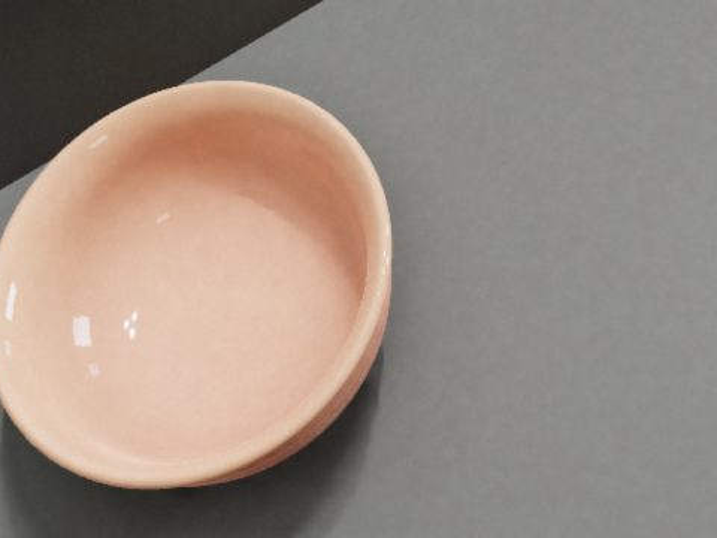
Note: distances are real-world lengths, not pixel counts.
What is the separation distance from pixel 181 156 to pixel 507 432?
11.0 cm

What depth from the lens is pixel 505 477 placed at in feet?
1.032

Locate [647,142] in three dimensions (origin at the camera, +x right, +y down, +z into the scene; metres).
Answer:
(0.073, -0.032, 0.339)

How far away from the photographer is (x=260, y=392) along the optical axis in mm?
333

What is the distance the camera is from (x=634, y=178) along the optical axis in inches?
13.23

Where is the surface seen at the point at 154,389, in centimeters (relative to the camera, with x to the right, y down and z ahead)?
(-5.2, 3.1, 34.1)

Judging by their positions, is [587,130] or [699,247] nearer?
[699,247]

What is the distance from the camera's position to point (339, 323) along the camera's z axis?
0.330m

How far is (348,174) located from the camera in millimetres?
313

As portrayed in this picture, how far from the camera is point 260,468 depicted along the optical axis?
0.993ft

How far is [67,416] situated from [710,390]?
15.2 cm

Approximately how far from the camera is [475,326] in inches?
13.10

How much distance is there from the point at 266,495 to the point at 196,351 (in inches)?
1.66

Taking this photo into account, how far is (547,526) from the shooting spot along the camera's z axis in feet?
1.007

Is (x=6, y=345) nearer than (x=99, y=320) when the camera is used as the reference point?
Yes

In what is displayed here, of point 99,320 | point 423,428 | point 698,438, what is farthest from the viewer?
point 99,320

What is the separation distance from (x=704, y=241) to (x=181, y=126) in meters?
0.133
